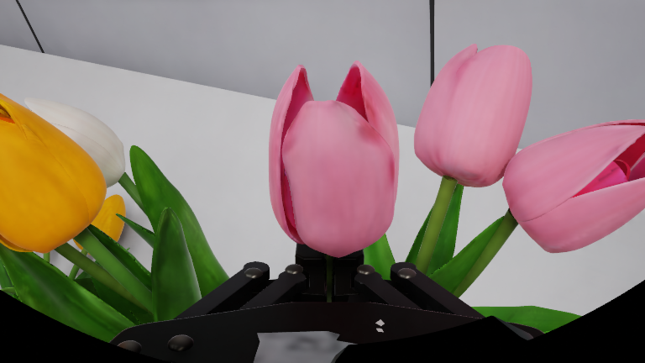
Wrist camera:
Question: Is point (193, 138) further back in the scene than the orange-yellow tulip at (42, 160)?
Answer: yes

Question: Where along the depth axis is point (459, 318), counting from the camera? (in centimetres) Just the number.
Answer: 15.9

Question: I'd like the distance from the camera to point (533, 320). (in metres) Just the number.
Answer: 0.241

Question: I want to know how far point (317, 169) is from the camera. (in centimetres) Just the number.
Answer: 15.6

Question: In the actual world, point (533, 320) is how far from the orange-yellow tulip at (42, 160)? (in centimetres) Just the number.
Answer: 15.8

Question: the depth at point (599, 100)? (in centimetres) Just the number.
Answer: 55.3

